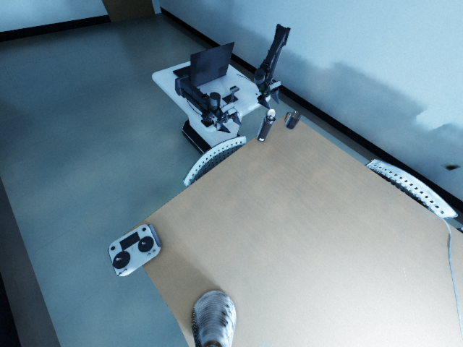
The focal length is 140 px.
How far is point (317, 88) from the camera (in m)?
2.078
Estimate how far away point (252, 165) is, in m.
0.881
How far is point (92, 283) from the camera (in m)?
1.131
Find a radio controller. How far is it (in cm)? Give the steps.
Location: (142, 244)
Edge pixels: (125, 234), (142, 264)
Size in the image = √((142 − 125)² + (264 − 234)²) = 34 px
Real size ≈ 14.6 cm
Distance = focal length × real size / size in the image = 140 × 14.6 / 34 = 60.1 cm
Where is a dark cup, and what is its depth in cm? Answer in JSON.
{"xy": [294, 115], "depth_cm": 102.7}
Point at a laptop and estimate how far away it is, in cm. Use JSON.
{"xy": [205, 62], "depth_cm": 102.1}
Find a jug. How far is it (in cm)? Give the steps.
Location: (212, 314)
Edge pixels: (190, 318), (235, 318)
Size in the image = 235 − 190 = 45 px
Real size ≈ 15.9 cm
Distance = focal length × real size / size in the image = 140 × 15.9 / 45 = 49.5 cm
